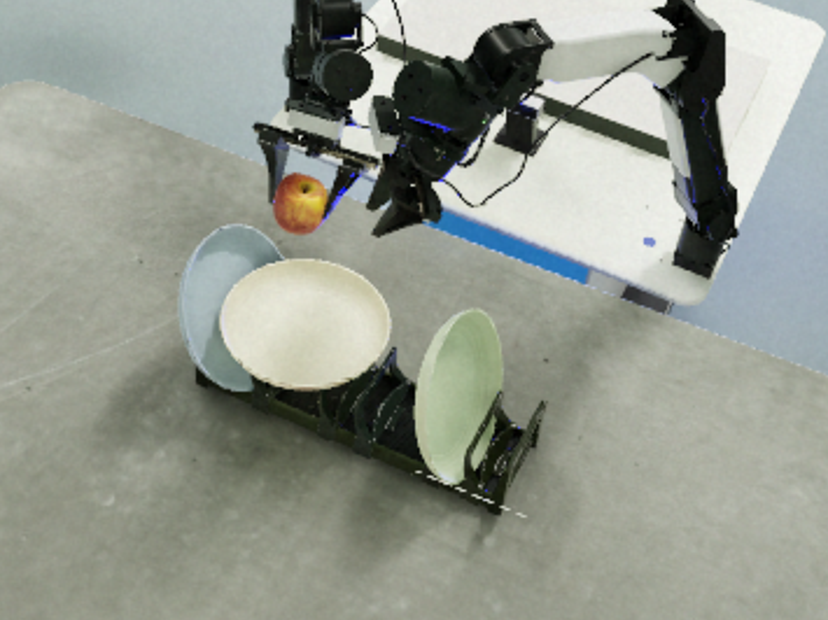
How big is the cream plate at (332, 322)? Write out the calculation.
True size ≈ 19.8 cm
Edges: (219, 323), (389, 323)
Size in the image = 389 − 219 = 170 px
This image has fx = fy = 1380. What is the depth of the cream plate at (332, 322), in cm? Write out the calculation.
Distance = focal length × true size ÷ size in the image = 1380 × 19.8 ÷ 170 = 160.7 cm
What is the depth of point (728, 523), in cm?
157.8
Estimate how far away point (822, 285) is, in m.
2.953
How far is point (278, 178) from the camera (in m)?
1.773
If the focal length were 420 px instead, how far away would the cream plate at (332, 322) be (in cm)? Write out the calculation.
Distance = focal length × true size ÷ size in the image = 420 × 19.8 ÷ 170 = 48.9 cm
